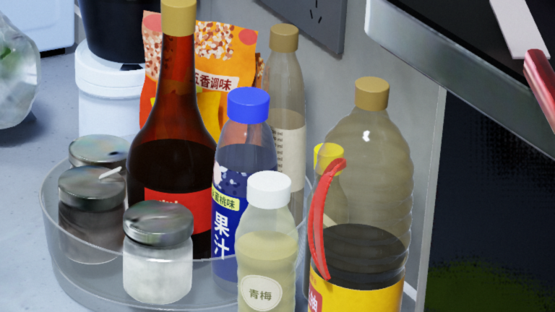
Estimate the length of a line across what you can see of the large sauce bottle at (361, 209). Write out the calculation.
Actual size ≈ 8.9 cm
Edge pixels: (310, 207), (411, 212)
Size in the image = √((411 - 310)² + (212 - 207)²) = 101 px
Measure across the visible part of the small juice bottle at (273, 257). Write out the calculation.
Actual size ≈ 5.6 cm
Edge pixels: (236, 257), (297, 257)
Size in the image = 297 - 236 = 61 px
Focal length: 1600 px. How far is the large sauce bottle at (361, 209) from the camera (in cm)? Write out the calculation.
Distance from the camera = focal length · actual size / size in the image = 1600 · 8.9 / 101 = 141.0 cm
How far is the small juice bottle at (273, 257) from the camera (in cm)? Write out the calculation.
Distance from the camera = focal length · actual size / size in the image = 1600 · 5.6 / 61 = 146.9 cm
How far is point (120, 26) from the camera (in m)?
1.739
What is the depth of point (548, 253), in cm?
118.7
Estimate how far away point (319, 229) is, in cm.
135.9
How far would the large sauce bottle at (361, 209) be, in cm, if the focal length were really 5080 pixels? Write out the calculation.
Distance from the camera = focal length · actual size / size in the image = 5080 · 8.9 / 101 = 447.6 cm
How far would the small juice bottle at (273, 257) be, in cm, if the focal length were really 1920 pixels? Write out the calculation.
Distance from the camera = focal length · actual size / size in the image = 1920 · 5.6 / 61 = 176.3 cm
